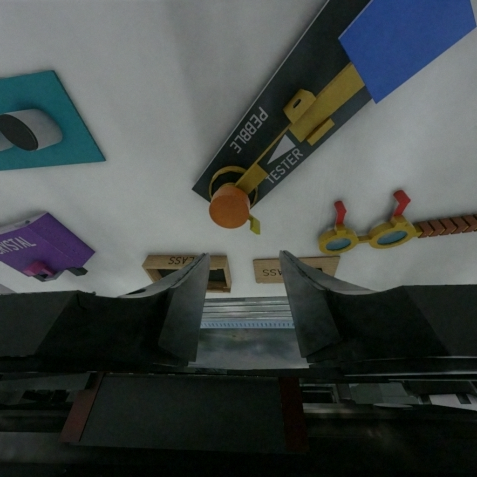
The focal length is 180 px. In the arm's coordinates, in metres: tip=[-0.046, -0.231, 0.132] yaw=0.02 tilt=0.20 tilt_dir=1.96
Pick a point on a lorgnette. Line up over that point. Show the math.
Lorgnette: pixel (462, 221)
Going straight down, the gripper lands at: (247, 215)
Error right in the image ≈ 0.246 m
Error up in the image ≈ -0.039 m
Image right, in the arm's axes = (cos(yaw), sin(yaw)) = (cos(0.02), sin(0.02)) = (1.000, 0.020)
Image up, in the arm's axes = (-sin(yaw), cos(yaw)) = (-0.020, 1.000)
Move = error right × image right + error up × image up = 0.246 × (1.000, 0.020) + (-0.039) × (-0.020, 1.000) = (0.247, -0.034) m
Target = tip + move = (-0.046, -0.231) + (0.247, -0.034) = (0.201, -0.265) m
Length of the move = √(0.247² + (-0.034)²) = 0.249 m
Lined up already (within 0.02 m)? 0.249 ≥ 0.02, so no
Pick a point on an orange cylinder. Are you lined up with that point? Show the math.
Orange cylinder: pixel (225, 205)
Going straight down, the gripper lands at: (247, 215)
Error right in the image ≈ -0.018 m
Error up in the image ≈ 0.021 m
Image right, in the arm's axes = (cos(yaw), sin(yaw)) = (cos(0.02), sin(0.02)) = (1.000, 0.020)
Image up, in the arm's axes = (-sin(yaw), cos(yaw)) = (-0.020, 1.000)
Move = error right × image right + error up × image up = -0.018 × (1.000, 0.020) + 0.021 × (-0.020, 1.000) = (-0.018, 0.021) m
Target = tip + move = (-0.046, -0.231) + (-0.018, 0.021) = (-0.064, -0.210) m
Length of the move = √((-0.018)² + 0.021²) = 0.028 m
Lined up (within 0.02 m)? 0.028 ≥ 0.02, so no
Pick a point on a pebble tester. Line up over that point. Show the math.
Pebble tester: pixel (332, 64)
Going straight down, the gripper lands at: (247, 215)
Error right in the image ≈ 0.062 m
Error up in the image ≈ 0.104 m
Image right, in the arm's axes = (cos(yaw), sin(yaw)) = (cos(0.02), sin(0.02)) = (1.000, 0.020)
Image up, in the arm's axes = (-sin(yaw), cos(yaw)) = (-0.020, 1.000)
Move = error right × image right + error up × image up = 0.062 × (1.000, 0.020) + 0.104 × (-0.020, 1.000) = (0.060, 0.105) m
Target = tip + move = (-0.046, -0.231) + (0.060, 0.105) = (0.014, -0.126) m
Length of the move = √(0.060² + 0.105²) = 0.121 m
Lined up already (within 0.02 m)? 0.121 ≥ 0.02, so no
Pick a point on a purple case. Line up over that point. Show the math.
Purple case: pixel (45, 239)
Going straight down, the gripper lands at: (247, 215)
Error right in the image ≈ -0.292 m
Error up in the image ≈ -0.055 m
Image right, in the arm's axes = (cos(yaw), sin(yaw)) = (cos(0.02), sin(0.02)) = (1.000, 0.020)
Image up, in the arm's axes = (-sin(yaw), cos(yaw)) = (-0.020, 1.000)
Move = error right × image right + error up × image up = -0.292 × (1.000, 0.020) + (-0.055) × (-0.020, 1.000) = (-0.291, -0.061) m
Target = tip + move = (-0.046, -0.231) + (-0.291, -0.061) = (-0.337, -0.292) m
Length of the move = √((-0.291)² + (-0.061)²) = 0.297 m
Lined up already (within 0.02 m)? 0.297 ≥ 0.02, so no
